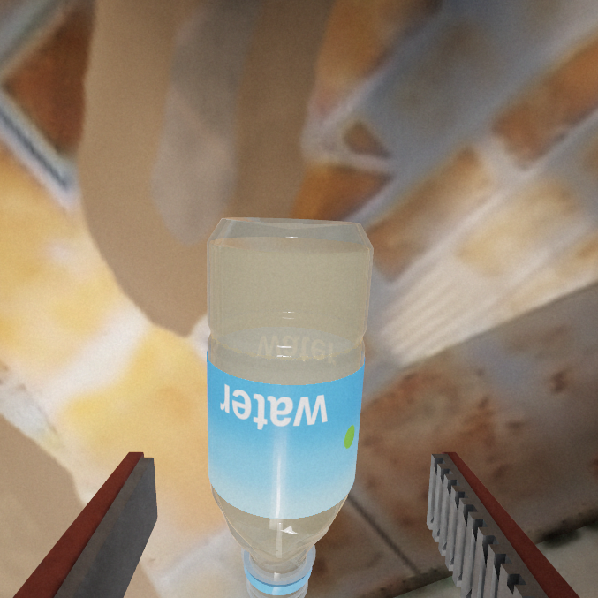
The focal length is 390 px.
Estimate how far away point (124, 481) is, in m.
0.09
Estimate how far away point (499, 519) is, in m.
0.08
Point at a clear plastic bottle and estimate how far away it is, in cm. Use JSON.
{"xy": [277, 507], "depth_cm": 12.7}
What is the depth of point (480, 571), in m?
0.07
